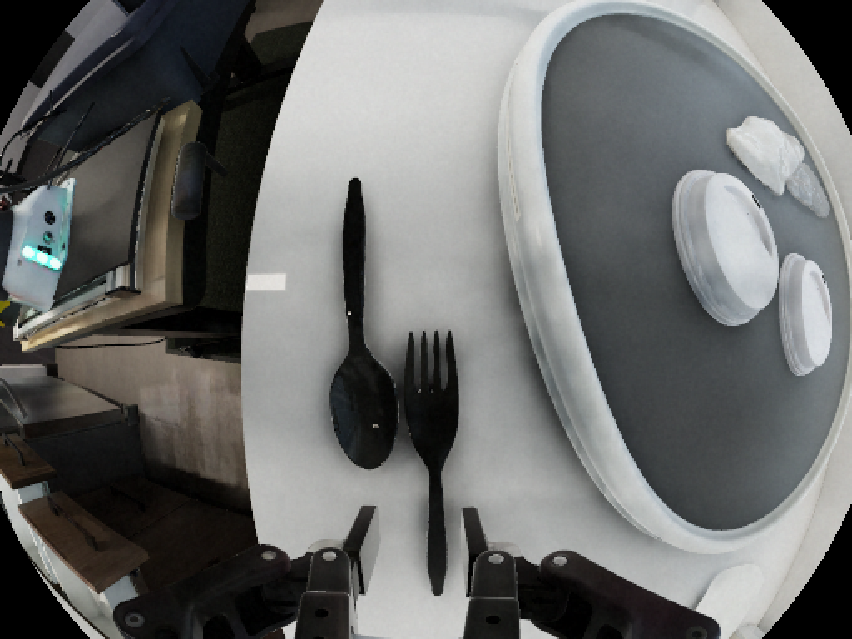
<question>Break down the path from the hand to the black plastic fork into its three gripper-frame parts. Answer in cm.</question>
<answer>right: 0.7, up: 3.6 and forward: 0.9</answer>
<question>Break down the path from the hand to the point at column 481, row 373 into its three gripper-frame parts. Answer in cm.</question>
<answer>right: 2.9, up: 6.6 and forward: 1.6</answer>
<question>Break down the path from the hand to the black spoon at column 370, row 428 into its three gripper-frame parts. Answer in cm.</question>
<answer>left: 2.1, up: 4.1 and forward: 1.5</answer>
